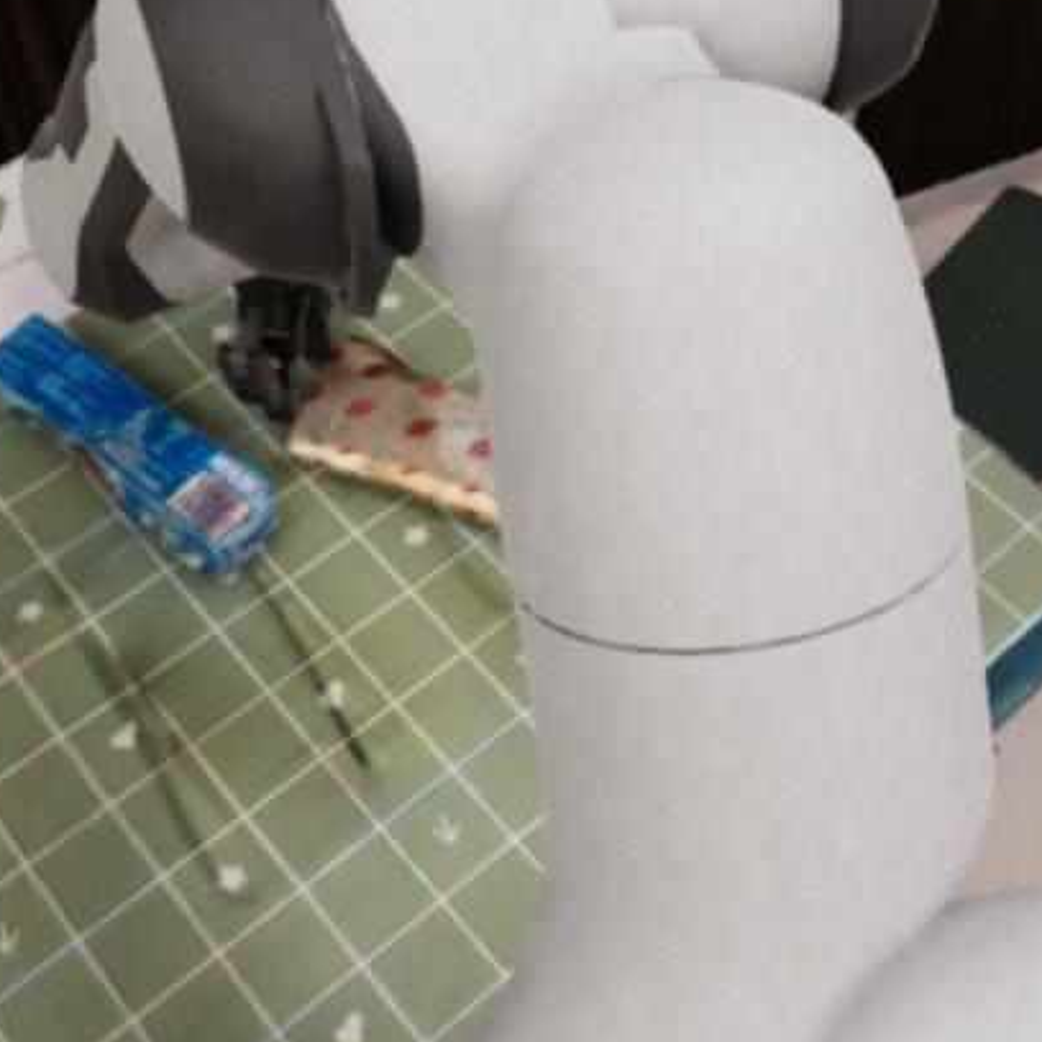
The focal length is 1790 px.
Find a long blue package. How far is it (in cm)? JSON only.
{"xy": [175, 508], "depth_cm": 99.3}
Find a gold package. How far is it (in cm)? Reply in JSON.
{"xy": [369, 390], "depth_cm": 106.2}
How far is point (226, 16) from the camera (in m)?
0.393
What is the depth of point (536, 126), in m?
0.398
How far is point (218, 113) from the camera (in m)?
0.396
